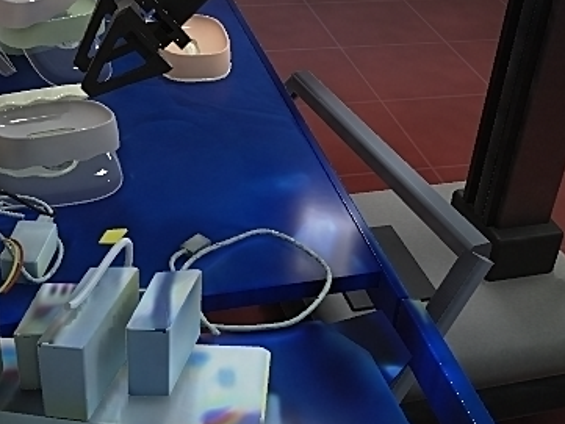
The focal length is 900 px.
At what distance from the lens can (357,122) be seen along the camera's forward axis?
1425 mm

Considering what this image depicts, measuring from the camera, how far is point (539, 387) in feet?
4.61

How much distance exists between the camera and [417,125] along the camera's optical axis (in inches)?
91.07

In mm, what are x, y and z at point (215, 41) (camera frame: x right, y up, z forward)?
(-90, 227, 1198)

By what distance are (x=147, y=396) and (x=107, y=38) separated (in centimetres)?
31.4

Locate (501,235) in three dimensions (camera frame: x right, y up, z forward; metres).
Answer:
(0.346, -0.037, 1.431)

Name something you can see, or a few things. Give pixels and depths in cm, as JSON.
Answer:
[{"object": "clear lid", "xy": [89, 186], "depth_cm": 89.8}, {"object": "white usb cable", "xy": [196, 251], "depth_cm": 83.9}, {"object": "grey soap dish", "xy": [10, 150], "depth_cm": 88.0}, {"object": "power strip", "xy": [149, 352], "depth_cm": 62.1}]

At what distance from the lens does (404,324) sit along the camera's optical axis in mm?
817

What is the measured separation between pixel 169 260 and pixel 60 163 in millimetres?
171

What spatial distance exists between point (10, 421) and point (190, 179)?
0.39 metres

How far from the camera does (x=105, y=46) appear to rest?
2.545 ft

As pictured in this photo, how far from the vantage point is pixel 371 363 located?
74.4 centimetres

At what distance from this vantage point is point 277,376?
0.72 meters

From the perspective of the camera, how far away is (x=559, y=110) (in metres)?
1.34

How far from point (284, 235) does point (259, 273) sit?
0.196 feet
